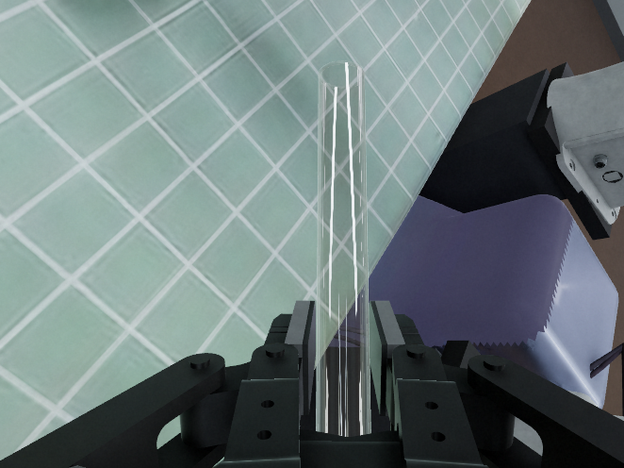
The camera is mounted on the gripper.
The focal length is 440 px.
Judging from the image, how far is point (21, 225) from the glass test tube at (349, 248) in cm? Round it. 16 centimetres
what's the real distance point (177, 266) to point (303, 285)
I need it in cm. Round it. 9 centimetres
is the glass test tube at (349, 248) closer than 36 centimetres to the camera yes
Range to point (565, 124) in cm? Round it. 57 centimetres
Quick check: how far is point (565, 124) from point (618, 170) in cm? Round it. 9 centimetres
